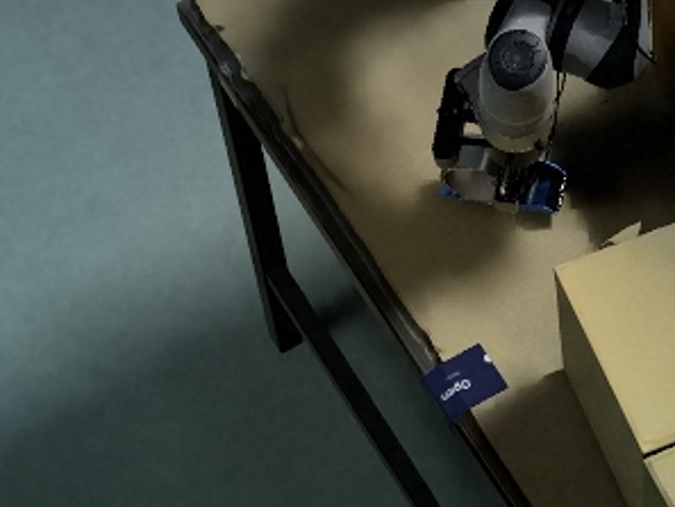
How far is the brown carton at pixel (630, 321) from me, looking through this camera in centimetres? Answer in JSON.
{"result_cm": 408}
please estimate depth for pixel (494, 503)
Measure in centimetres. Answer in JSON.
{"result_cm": 526}
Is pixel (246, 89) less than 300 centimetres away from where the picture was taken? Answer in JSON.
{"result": false}
